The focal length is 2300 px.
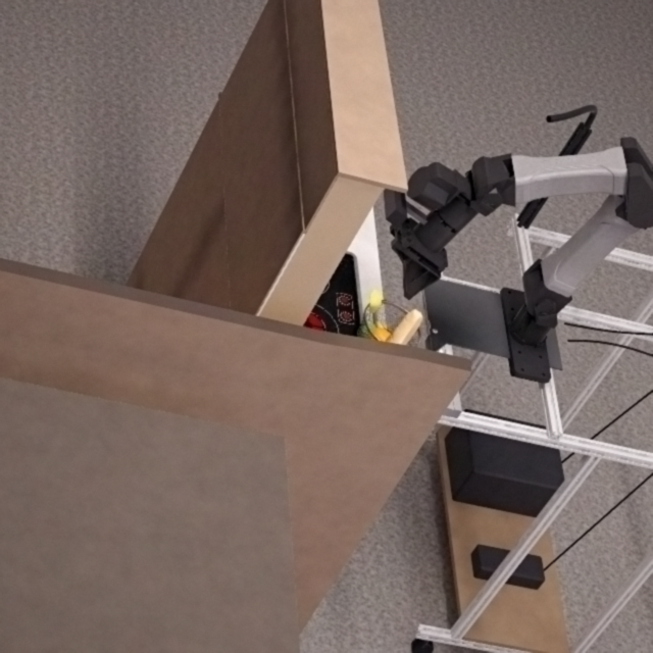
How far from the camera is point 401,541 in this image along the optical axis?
14.834 feet

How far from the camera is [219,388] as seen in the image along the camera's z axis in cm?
366.3

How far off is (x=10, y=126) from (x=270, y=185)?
131.1 centimetres

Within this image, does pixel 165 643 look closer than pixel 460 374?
Yes

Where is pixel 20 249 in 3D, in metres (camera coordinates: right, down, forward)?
(-0.614, -0.155, 4.633)

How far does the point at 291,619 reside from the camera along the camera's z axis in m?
3.385

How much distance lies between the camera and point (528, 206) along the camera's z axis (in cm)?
417.0

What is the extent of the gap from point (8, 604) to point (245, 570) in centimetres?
38.4

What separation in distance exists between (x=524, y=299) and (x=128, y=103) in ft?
4.450

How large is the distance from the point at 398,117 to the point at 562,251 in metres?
1.615

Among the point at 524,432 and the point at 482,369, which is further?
the point at 482,369

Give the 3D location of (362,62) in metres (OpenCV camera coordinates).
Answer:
(0.057, -0.412, 3.601)

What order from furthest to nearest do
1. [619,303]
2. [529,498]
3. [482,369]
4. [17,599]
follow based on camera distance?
1. [619,303]
2. [482,369]
3. [529,498]
4. [17,599]

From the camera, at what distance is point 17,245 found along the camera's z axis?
463.7 centimetres

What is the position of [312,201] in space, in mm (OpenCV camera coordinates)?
(-21, -189, 3489)

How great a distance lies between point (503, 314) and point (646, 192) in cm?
43.2

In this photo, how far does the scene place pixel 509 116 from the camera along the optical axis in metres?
5.570

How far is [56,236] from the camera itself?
4.697m

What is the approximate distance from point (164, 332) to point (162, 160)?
1468mm

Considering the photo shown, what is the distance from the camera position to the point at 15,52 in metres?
5.016

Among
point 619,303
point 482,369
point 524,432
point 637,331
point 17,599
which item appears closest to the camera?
point 17,599

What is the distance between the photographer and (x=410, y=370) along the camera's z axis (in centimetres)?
366.4

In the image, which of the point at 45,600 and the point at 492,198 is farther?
the point at 492,198
